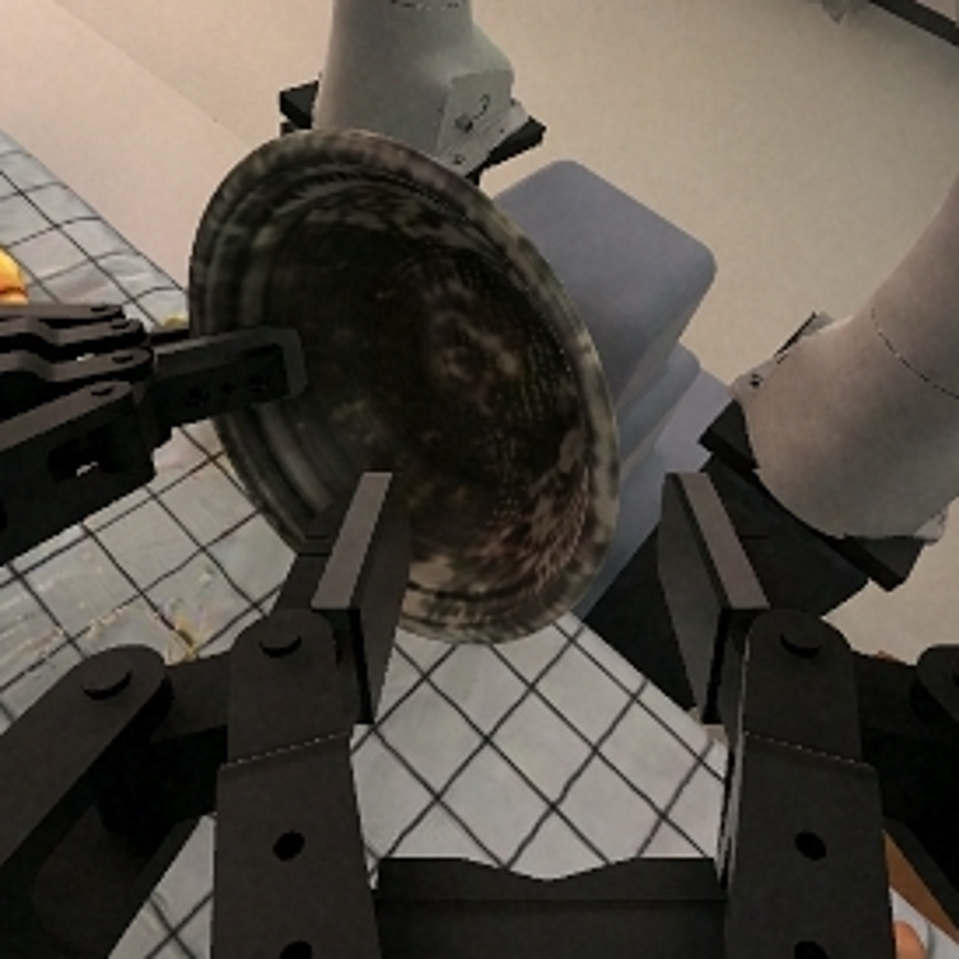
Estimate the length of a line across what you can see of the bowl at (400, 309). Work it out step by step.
Physical size ≈ 12.9 cm
Edge pixels: (278, 137), (528, 636)
Size in the image = √((528 - 278)² + (636 - 137)²) = 558 px
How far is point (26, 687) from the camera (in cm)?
35.7
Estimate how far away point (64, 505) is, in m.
0.161
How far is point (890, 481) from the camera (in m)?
0.481
